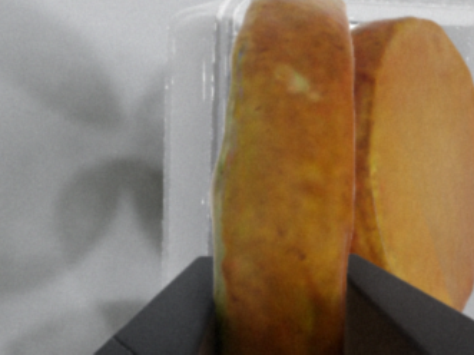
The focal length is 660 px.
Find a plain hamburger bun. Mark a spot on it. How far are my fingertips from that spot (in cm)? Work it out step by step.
Where the fingertips would meet: pixel (273, 285), depth ≈ 11.1 cm
Plain hamburger bun: pixel (277, 76), depth ≈ 9.1 cm
Ahead = object depth − fingertip depth = 9.1 − 11.1 = -2.0 cm
Right of the fingertips ≈ -0.1 cm
Down from the fingertips ≈ -3.3 cm
Total distance = √(ahead² + right² + down²) = √((-2.0)² + (-0.1)² + (-3.3)²) = 3.9 cm
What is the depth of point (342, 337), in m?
0.082
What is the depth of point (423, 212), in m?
0.193
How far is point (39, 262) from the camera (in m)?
0.200
